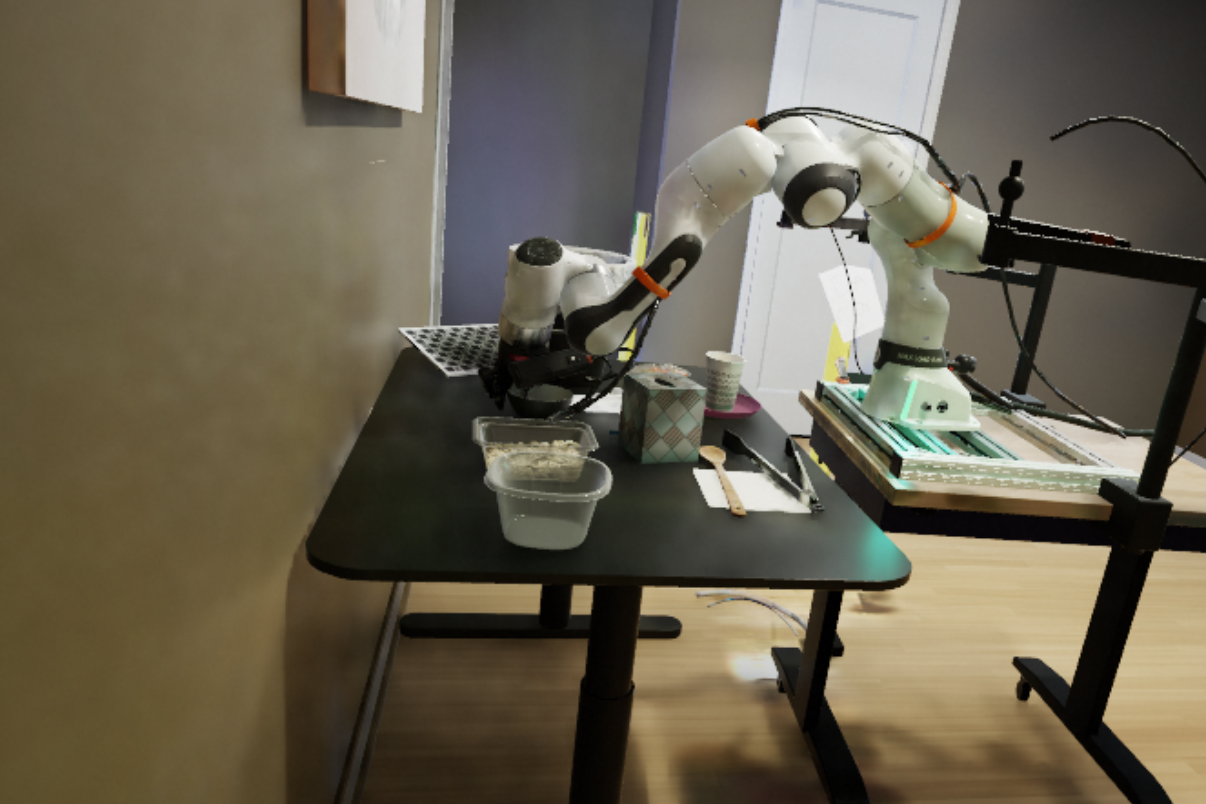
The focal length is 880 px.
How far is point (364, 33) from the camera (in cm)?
107.0
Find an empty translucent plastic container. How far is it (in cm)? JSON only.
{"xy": [561, 504], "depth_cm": 109.3}
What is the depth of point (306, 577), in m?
1.143
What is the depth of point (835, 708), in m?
2.118
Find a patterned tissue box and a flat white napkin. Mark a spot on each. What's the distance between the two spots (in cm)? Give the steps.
Patterned tissue box: pixel (677, 410), depth ≈ 149.7 cm
Flat white napkin: pixel (753, 486), depth ≈ 145.2 cm
Gap across the image ≈ 18.0 cm
Depth gap = 149.7 - 145.2 = 4.5 cm
Straight-line distance = √(gap across the image² + depth gap²) = √(18.0² + 4.5²) = 18.6 cm
